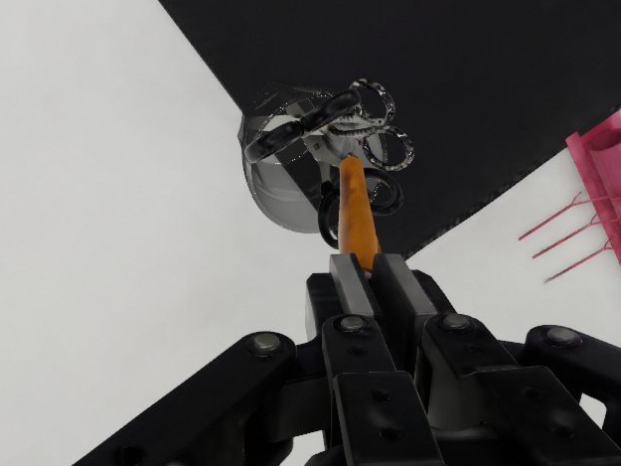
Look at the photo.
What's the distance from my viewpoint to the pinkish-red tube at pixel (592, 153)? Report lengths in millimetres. Roughly 507 mm.
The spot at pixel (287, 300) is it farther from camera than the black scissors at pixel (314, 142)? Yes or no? yes
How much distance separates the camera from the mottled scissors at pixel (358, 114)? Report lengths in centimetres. Approximately 33.1 cm.
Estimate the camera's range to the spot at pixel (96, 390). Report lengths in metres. Approximately 0.487 m.
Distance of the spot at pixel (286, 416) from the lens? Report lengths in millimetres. Looks like 117 mm.
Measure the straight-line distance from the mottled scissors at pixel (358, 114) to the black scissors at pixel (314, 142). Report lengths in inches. Roughly 2.3 in in a straight line.
